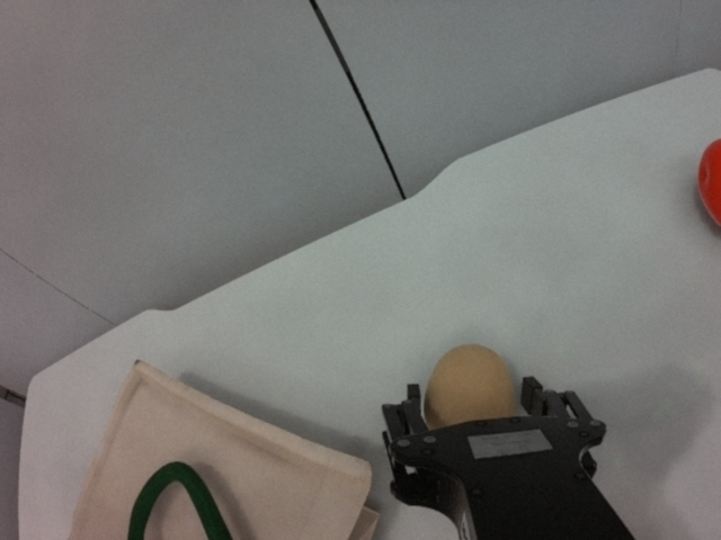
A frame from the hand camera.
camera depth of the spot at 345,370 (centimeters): 26
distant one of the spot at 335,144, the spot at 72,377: spot at 72,377
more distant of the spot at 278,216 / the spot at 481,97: spot at 278,216
